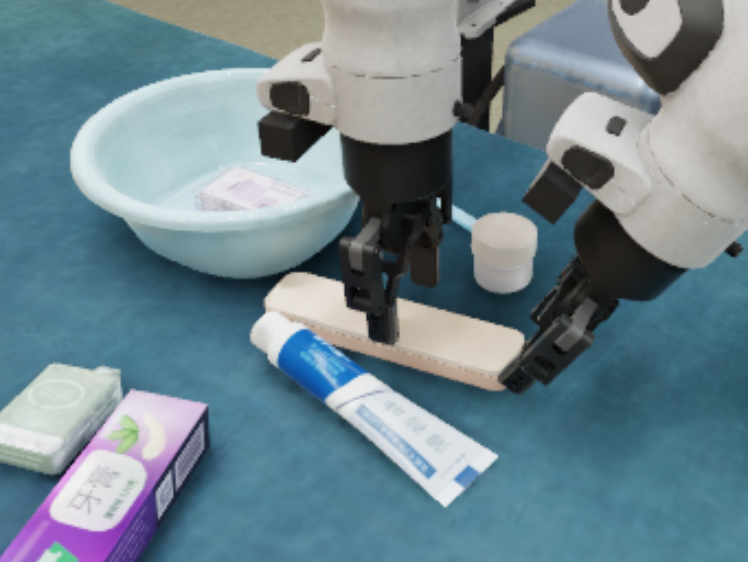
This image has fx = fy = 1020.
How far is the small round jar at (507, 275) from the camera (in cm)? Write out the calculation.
True size ≈ 4.7 cm
Endpoints: (474, 274), (530, 277)
Size in pixels = √((530 − 474)² + (277 − 274)²) = 56 px
Distance from the camera = focal length × true size / size in pixels = 1020 × 4.7 / 56 = 85.6 cm
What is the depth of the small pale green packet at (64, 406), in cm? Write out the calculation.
True size ≈ 9.9 cm
Endpoints: (8, 463), (105, 366)
Size in pixels = √((105 − 8)² + (463 − 366)²) = 137 px
Distance from the camera = focal length × true size / size in pixels = 1020 × 9.9 / 137 = 73.7 cm
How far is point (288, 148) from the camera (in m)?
0.67
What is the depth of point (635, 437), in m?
0.72
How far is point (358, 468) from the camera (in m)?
0.68
